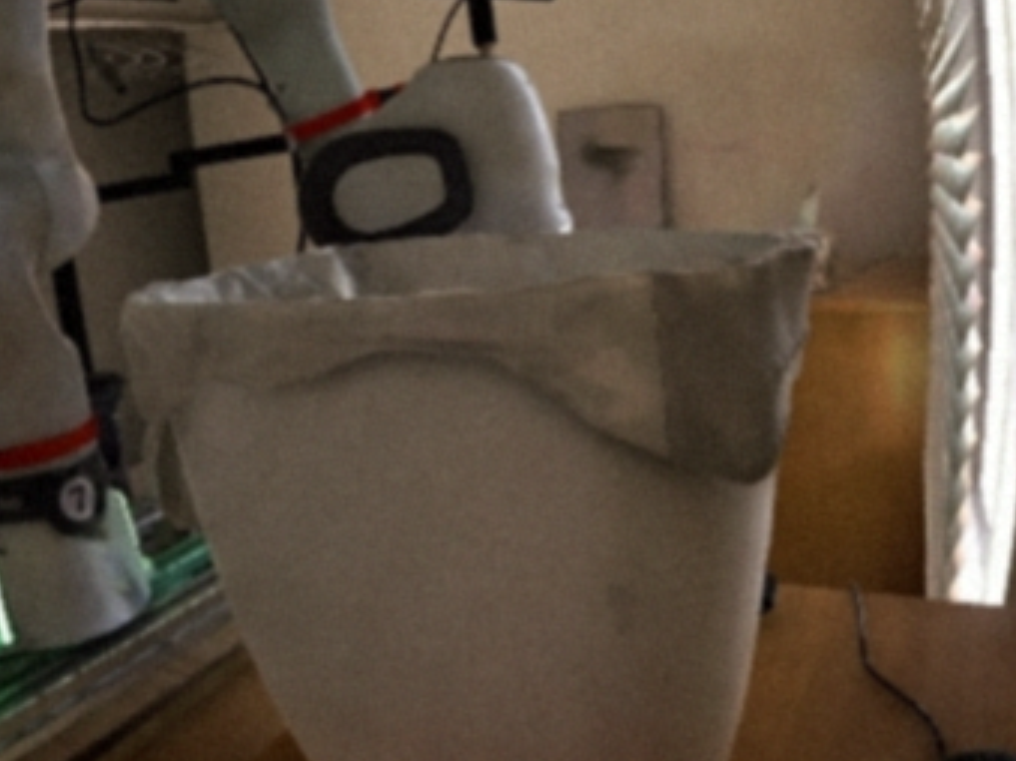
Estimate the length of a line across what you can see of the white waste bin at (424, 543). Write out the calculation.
Real span: about 24.7 cm
Opposite edges: (201, 523), (743, 703)
Apparent span = sqrt((743 - 201)^2 + (703 - 523)^2) = 571 px
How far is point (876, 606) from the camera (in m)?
0.65
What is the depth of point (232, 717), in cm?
73.9
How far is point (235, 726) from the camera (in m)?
0.74
